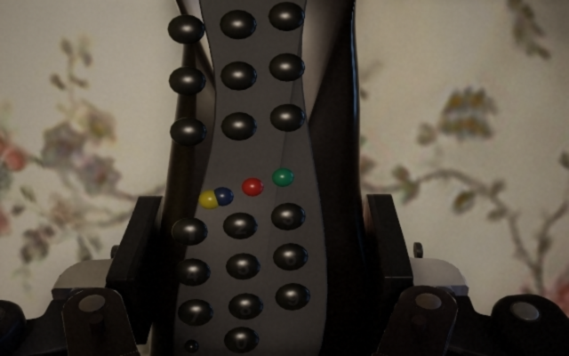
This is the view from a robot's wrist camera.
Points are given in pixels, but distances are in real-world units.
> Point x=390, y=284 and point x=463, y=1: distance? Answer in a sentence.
Going straight from point x=390, y=284 to point x=463, y=1 covers 11.6 centimeters.
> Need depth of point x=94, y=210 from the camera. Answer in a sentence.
Point x=94, y=210 appears at a camera distance of 19.0 centimeters.
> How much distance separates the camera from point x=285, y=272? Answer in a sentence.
The distance from the camera to point x=285, y=272 is 14.4 centimeters.
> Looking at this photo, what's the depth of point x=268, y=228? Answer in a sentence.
The distance between the lens and point x=268, y=228 is 14.3 centimeters.
